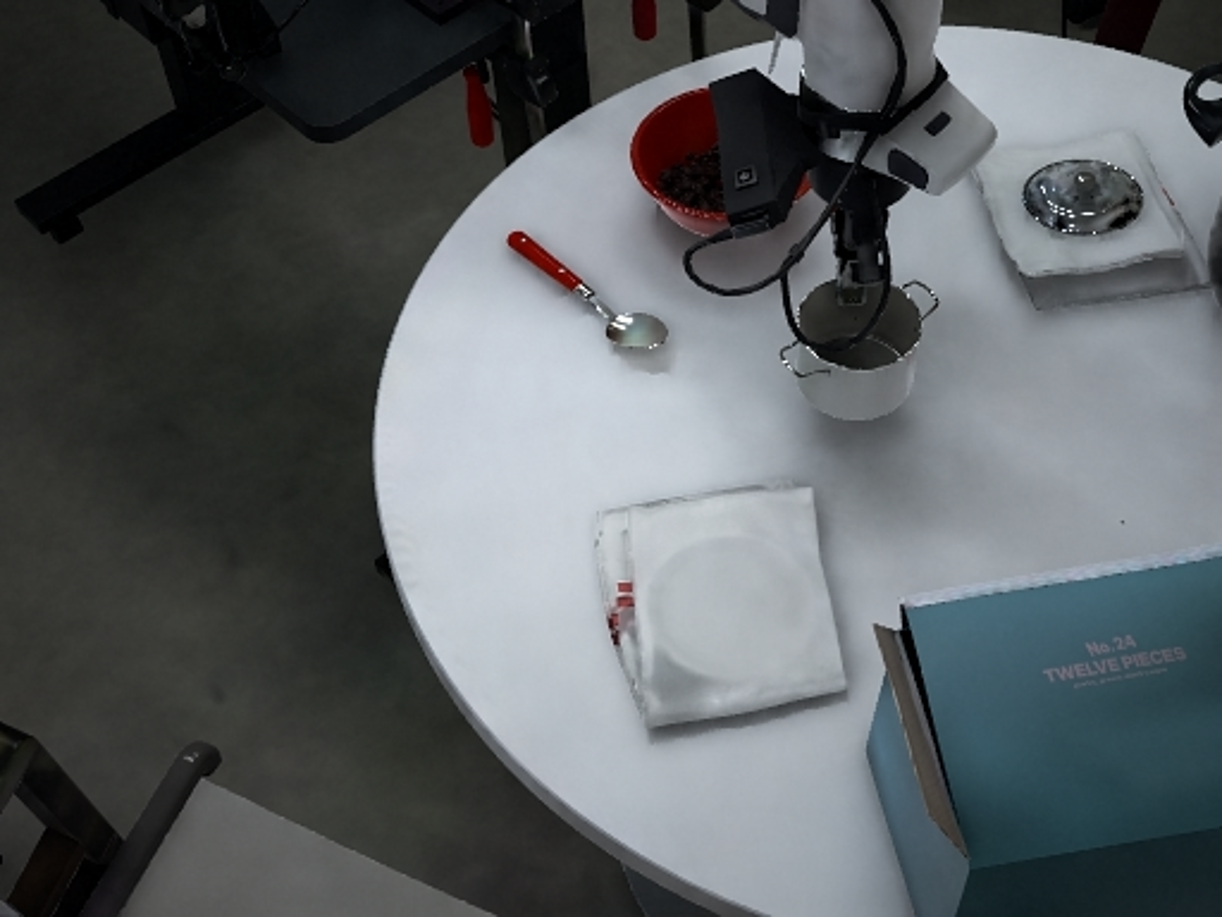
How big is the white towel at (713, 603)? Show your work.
Actual span ≈ 15.6 cm
Edge pixels: (608, 622), (825, 584)
Apparent span = √((825 - 608)² + (622 - 584)²) = 220 px
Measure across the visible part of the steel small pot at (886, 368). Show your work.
Actual span ≈ 9.9 cm
Edge pixels: (805, 398), (921, 330)
Apparent span = √((921 - 805)² + (398 - 330)²) = 134 px
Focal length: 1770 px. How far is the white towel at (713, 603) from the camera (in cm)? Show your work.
Distance from the camera = focal length · actual span / apparent span = 1770 · 15.6 / 220 = 125.5 cm
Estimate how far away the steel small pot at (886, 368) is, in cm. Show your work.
Distance from the camera = focal length · actual span / apparent span = 1770 · 9.9 / 134 = 130.8 cm
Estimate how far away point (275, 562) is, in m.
2.213
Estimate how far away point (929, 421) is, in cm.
136.3
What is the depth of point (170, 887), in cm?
131.2
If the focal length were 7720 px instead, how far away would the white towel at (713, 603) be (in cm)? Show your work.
Distance from the camera = focal length · actual span / apparent span = 7720 · 15.6 / 220 = 547.4 cm
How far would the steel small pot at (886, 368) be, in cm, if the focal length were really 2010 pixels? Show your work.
Distance from the camera = focal length · actual span / apparent span = 2010 · 9.9 / 134 = 148.5 cm
